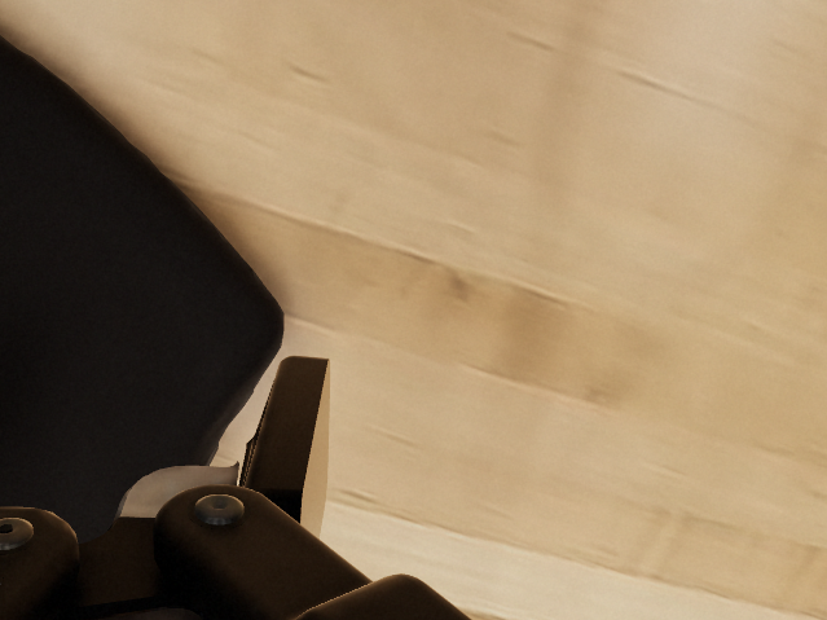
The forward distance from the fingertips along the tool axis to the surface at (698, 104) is 119 mm.
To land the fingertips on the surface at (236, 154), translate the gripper 74 mm to the left, 9 mm up and 111 mm forward.
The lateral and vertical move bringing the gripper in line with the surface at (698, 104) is 33 mm to the right and 19 mm up.
